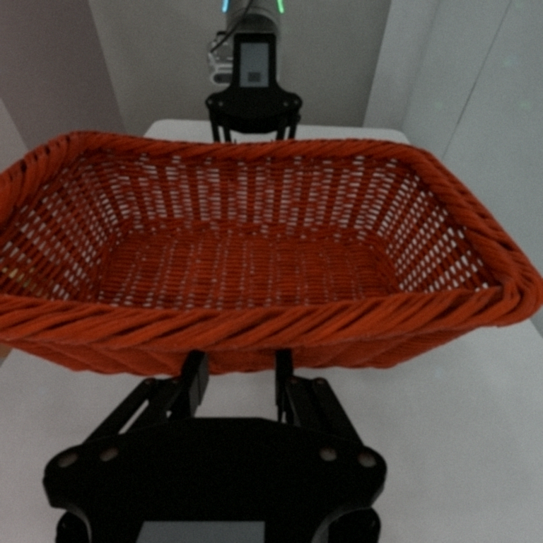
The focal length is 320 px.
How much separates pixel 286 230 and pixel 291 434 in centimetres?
22.0

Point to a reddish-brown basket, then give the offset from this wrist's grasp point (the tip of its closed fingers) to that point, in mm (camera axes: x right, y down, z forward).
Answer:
[388,324], offset (61, -25, -29)

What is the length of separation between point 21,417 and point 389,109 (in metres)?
0.898

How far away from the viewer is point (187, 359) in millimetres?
142

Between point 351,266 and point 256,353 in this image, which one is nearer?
point 256,353

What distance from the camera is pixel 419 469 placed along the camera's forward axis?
0.829 feet

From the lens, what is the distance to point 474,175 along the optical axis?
18.85 inches

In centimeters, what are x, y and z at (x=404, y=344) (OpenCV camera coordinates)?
(6.8, 3.7, 16.2)

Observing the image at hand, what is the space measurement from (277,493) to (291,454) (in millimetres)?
13

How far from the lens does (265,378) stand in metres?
0.303

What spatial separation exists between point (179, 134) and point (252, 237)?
1.680 ft

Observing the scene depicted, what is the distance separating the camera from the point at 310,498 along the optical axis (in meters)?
0.075

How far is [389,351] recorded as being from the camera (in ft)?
0.562

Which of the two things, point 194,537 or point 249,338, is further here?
point 249,338

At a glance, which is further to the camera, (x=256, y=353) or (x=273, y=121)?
(x=273, y=121)

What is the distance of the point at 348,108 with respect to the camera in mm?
812

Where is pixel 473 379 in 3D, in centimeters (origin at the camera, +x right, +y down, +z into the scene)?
(19.6, 10.5, 30.9)

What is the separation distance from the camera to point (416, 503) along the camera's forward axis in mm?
237
